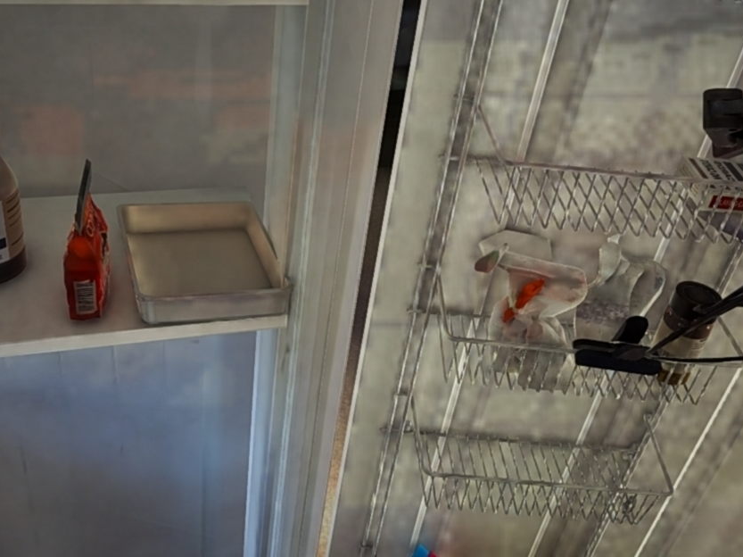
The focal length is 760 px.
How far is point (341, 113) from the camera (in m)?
0.757
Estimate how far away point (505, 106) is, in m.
0.711
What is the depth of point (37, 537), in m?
1.451
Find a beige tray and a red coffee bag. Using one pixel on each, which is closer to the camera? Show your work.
Beige tray: at (207, 252), depth ≈ 97.5 cm
Red coffee bag: at (82, 289), depth ≈ 82.8 cm
Depths: 82.8 < 97.5
Closer to the camera: red coffee bag
